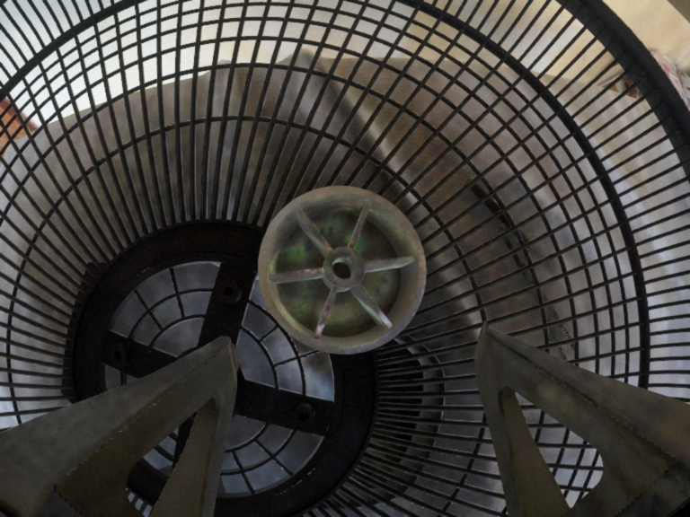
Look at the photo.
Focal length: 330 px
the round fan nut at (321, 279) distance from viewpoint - 11.3 centimetres
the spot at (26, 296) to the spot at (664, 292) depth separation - 2.3 centimetres
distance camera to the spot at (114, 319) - 10.5 centimetres
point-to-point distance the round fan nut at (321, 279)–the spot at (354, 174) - 4.4 centimetres
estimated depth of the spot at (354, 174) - 12.6 centimetres
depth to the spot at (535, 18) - 10.9 centimetres
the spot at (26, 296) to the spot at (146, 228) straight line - 11.6 centimetres
